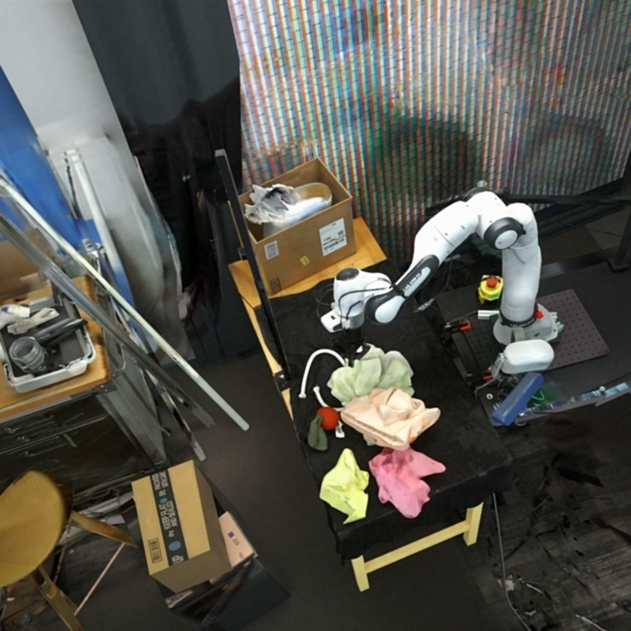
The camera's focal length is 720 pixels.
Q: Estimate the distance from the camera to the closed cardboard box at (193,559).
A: Approximately 2.33 m
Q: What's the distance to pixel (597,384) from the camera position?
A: Approximately 2.50 m
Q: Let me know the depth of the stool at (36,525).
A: Approximately 2.48 m
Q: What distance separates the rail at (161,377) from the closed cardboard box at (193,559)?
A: Approximately 0.90 m
